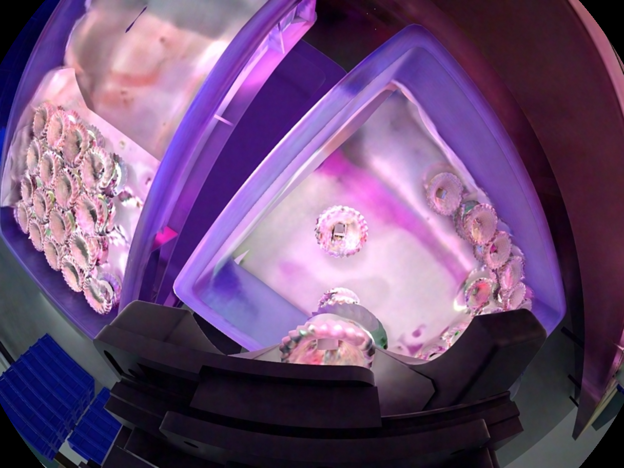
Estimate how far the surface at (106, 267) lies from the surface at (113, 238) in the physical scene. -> 6.4 cm
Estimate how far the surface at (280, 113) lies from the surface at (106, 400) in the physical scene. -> 199.7 cm
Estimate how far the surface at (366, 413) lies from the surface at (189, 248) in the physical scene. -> 48.5 cm
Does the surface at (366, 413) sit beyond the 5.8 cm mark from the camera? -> nope
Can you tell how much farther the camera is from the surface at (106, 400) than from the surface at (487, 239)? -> 67.3 cm
